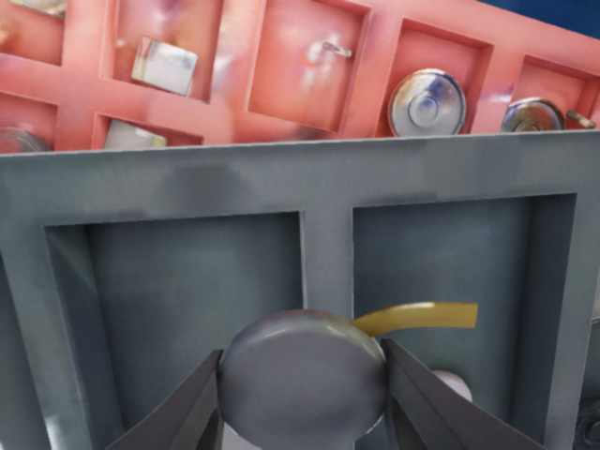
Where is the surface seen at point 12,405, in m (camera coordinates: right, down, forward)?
(-0.156, 0.098, 0.215)

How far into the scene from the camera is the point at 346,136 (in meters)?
0.21

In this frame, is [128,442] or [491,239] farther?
[491,239]

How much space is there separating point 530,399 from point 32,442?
0.940 feet

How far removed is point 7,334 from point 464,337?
0.825 feet

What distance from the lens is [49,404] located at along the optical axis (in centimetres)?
18.2

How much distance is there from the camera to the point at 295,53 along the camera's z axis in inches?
8.33

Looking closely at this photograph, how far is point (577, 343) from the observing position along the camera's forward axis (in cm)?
21.0

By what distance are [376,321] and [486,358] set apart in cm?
18.5

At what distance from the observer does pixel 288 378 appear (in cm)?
9.6

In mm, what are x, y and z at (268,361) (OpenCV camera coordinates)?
(-7, 32, 94)

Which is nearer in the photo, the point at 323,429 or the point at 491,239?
the point at 323,429

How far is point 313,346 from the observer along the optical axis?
0.09 m

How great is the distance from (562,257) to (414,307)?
14.8 cm

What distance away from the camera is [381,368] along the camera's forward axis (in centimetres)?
9.6

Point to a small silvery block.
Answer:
(148, 67)

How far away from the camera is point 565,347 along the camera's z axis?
0.686 ft

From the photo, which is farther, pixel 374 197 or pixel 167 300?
pixel 167 300
